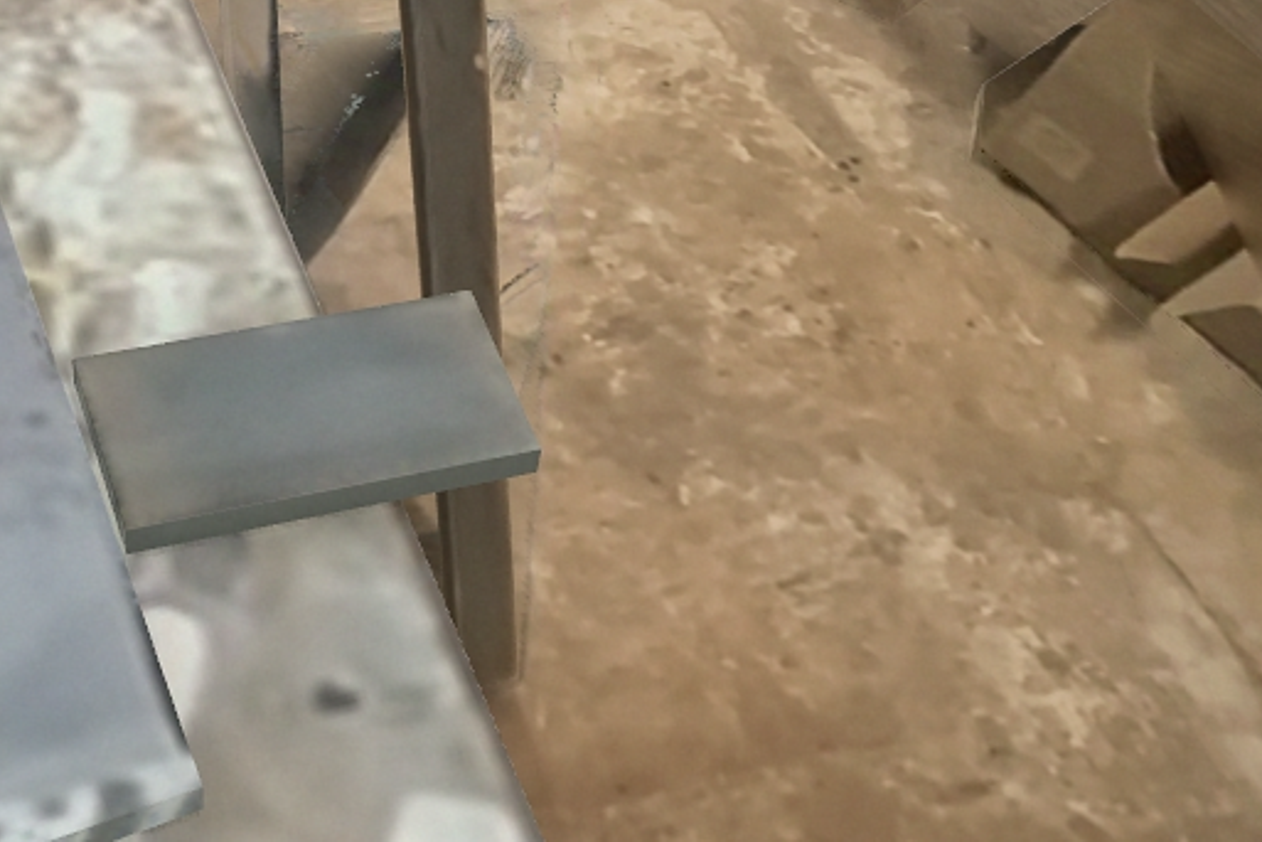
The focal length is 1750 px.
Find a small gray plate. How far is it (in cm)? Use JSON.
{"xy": [439, 387], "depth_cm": 23.5}
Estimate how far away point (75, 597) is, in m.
0.203
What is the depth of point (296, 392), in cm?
23.1
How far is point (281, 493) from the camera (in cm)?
21.8
